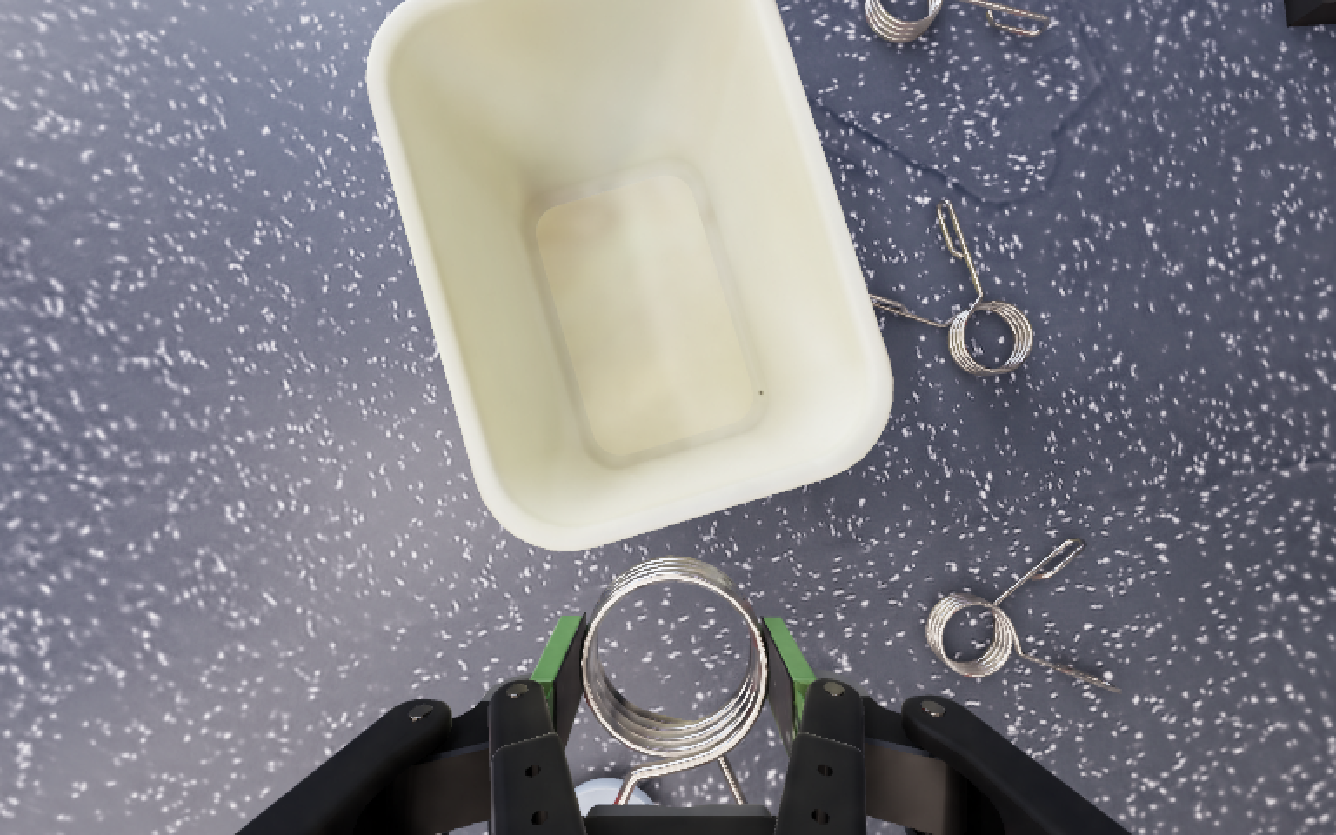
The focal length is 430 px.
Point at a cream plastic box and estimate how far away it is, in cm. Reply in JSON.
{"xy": [715, 369], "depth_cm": 34.5}
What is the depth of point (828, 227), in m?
0.200
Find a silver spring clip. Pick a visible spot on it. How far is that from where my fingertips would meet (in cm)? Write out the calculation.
Where the fingertips would meet: pixel (673, 642), depth ≈ 14.4 cm
Silver spring clip: pixel (647, 736), depth ≈ 13.4 cm
Ahead = object depth - fingertip depth = 13.4 - 14.4 = -1.0 cm
Right of the fingertips ≈ -0.8 cm
Down from the fingertips ≈ 2.4 cm
Distance = sqrt(ahead^2 + right^2 + down^2) = sqrt((-1.0)^2 + (-0.8)^2 + 2.4^2) = 2.7 cm
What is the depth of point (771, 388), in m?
0.329
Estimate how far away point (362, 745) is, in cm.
8.1
